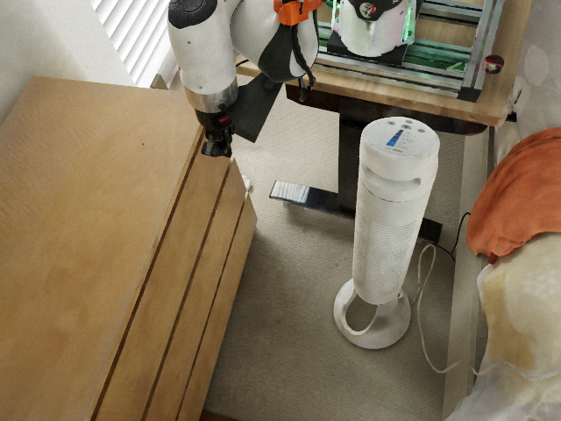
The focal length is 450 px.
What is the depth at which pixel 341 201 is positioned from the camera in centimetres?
153.8

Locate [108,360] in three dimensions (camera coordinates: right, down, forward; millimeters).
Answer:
(-300, 260, 789)

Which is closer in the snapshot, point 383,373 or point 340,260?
point 383,373

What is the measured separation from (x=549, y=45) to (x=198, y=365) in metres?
1.263

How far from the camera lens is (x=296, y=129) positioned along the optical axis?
1943 millimetres

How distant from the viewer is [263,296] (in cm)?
161.4

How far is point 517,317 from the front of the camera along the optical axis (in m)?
0.888

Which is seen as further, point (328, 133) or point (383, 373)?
point (328, 133)

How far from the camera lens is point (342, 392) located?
143.4cm

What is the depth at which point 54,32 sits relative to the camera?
1248 millimetres

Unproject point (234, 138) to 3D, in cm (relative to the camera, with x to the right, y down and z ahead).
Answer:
(-19.9, -31.2, 195.7)

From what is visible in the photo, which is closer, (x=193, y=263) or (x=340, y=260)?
(x=193, y=263)

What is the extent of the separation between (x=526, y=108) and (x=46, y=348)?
46.74 inches

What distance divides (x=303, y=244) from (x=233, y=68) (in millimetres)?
1062

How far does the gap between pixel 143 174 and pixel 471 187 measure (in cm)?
97.9

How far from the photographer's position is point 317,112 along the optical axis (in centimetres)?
197.3

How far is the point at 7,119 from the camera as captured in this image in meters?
1.090
